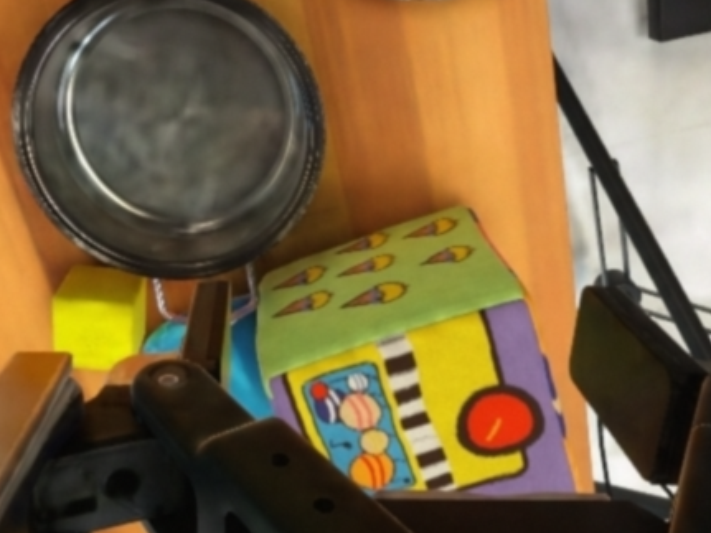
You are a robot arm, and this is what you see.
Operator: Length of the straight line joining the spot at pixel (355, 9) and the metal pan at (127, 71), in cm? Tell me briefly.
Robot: Close to 8.0 cm.
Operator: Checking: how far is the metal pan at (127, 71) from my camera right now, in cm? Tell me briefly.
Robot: I'd say 25.1 cm.
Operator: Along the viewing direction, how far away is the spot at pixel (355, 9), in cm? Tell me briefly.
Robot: It's roughly 25.1 cm from the lens.
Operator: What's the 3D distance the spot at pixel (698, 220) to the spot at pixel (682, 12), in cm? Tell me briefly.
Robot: ~25.4 cm
